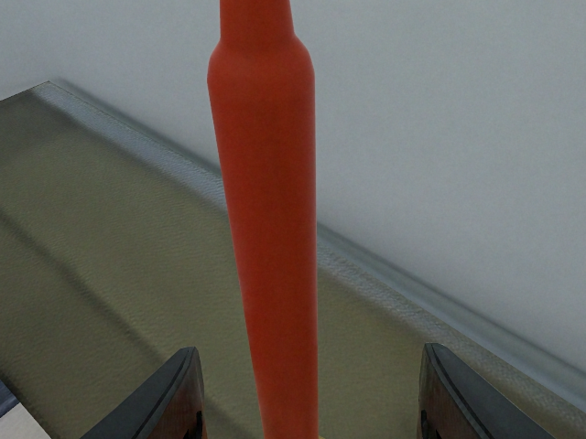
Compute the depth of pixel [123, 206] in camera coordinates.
344 millimetres, roughly.
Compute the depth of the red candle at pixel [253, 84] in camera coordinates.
49 millimetres, roughly.
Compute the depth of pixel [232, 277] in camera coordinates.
294 millimetres, roughly.
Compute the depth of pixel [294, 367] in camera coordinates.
84 millimetres, roughly.
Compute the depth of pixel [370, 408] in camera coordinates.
234 millimetres, roughly.
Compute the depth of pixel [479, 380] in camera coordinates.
82 millimetres, roughly.
